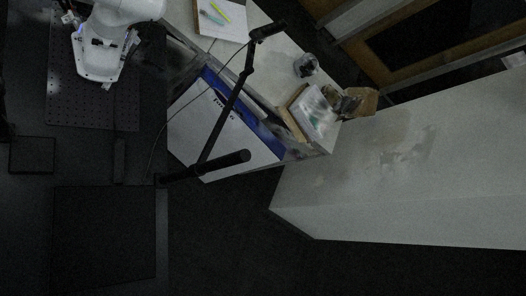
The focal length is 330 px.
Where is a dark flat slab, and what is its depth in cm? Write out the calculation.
Pixel: (96, 253)
Endpoints: (101, 185), (101, 287)
Size in pixels = 287 - 185 = 102 px
Physical size ≈ 32.7 cm
Depth = focal length · physical size / size in pixels = 330 · 32.7 / 102 = 105.8 cm
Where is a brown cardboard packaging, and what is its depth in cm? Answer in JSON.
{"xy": [301, 135], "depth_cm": 177.1}
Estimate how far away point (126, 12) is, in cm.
93.6
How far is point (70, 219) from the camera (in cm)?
103.7
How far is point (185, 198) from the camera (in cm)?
246.4
